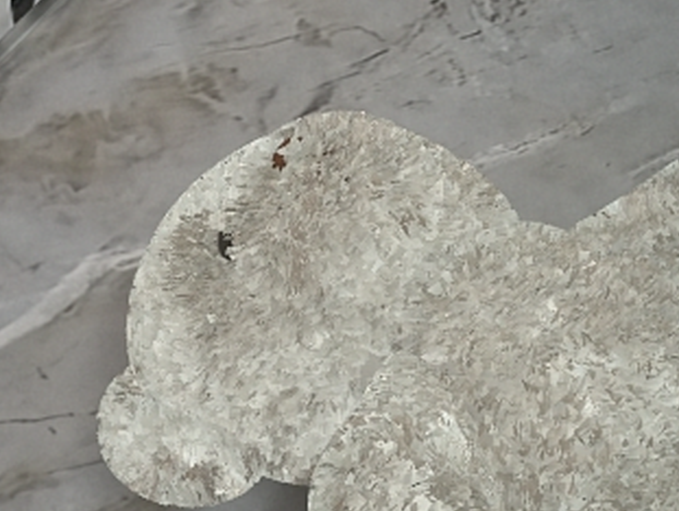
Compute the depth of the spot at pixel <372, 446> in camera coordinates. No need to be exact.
51 centimetres
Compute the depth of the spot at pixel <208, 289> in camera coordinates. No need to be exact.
61 centimetres
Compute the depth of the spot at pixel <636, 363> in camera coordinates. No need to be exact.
55 centimetres
